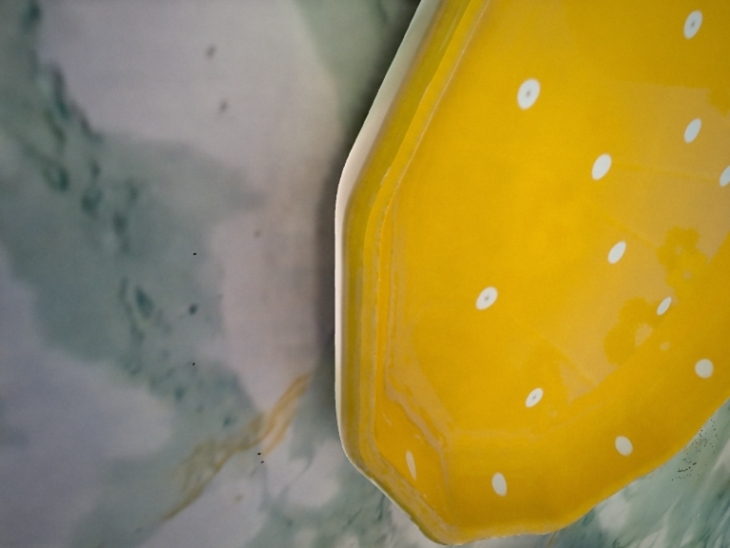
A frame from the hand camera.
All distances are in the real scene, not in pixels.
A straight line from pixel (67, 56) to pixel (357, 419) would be 3 in long.
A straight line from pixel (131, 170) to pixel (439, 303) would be 3 in long.
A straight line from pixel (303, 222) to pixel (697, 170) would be 4 in long.
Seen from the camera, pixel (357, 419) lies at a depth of 5 in.
